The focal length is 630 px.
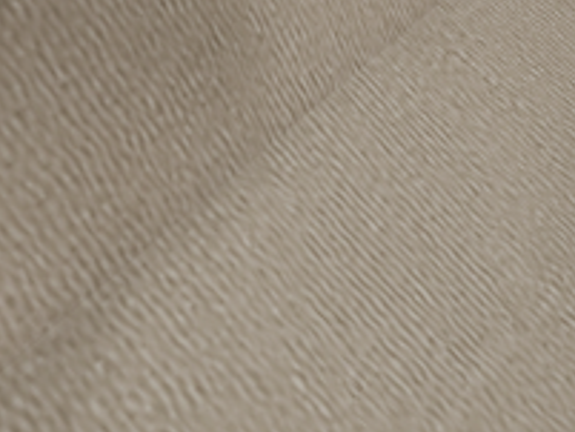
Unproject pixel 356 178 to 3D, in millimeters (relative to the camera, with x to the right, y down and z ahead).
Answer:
(16, -9, 146)

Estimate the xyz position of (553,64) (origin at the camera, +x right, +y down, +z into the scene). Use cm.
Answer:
(7.6, -4.4, 17.2)

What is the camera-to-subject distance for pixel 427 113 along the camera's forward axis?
15.7 cm

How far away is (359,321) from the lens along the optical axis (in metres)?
0.135

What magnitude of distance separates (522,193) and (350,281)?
2.04 inches

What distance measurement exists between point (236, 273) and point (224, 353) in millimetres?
16

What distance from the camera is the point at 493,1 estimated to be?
176 millimetres

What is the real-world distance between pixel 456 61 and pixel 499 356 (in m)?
0.076

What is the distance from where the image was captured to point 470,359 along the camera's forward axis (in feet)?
0.451

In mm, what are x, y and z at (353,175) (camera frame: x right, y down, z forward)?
(16, -10, 146)

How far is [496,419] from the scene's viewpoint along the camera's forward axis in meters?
0.134

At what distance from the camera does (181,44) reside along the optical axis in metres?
0.130

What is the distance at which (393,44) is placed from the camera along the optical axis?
16.2 cm

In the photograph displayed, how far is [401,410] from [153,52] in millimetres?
88

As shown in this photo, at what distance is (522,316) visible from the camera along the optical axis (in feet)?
0.471

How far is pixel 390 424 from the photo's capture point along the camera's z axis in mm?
129
